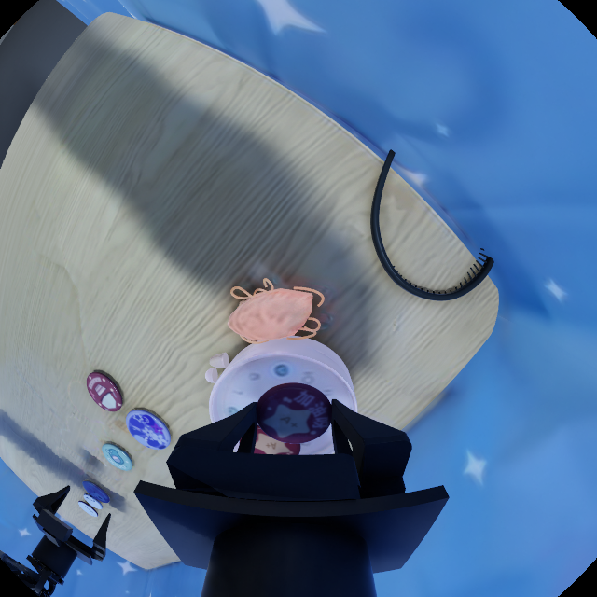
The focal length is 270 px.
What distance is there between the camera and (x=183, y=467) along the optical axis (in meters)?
0.080

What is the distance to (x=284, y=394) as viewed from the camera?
15.7cm

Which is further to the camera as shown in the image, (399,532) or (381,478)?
(381,478)

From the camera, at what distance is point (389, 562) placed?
0.240ft

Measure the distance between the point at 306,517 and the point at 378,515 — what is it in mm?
22

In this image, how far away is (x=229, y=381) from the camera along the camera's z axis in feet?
0.670

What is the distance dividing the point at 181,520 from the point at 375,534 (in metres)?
0.065

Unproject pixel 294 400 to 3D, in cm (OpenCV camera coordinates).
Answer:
(-0.3, 6.2, 15.8)

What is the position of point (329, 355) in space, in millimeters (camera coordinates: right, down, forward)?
(24, 45, 209)

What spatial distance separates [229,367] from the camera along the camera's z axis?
19.2 cm

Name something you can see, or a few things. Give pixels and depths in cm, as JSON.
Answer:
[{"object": "black plastic headband", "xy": [395, 279], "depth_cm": 20.5}, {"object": "blue brooch", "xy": [117, 454], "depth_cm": 26.0}, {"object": "magenta star brooch", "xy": [295, 415], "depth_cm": 16.1}, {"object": "peach hair tie", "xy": [257, 308], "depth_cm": 19.4}]

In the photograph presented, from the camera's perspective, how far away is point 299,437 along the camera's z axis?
0.165 metres

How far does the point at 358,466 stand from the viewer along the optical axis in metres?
0.094

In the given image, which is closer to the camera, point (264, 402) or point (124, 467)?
point (264, 402)

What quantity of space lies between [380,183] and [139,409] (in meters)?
0.319

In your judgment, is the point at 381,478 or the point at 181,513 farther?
the point at 381,478

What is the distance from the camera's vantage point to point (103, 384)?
234mm

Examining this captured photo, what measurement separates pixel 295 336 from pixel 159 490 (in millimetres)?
166
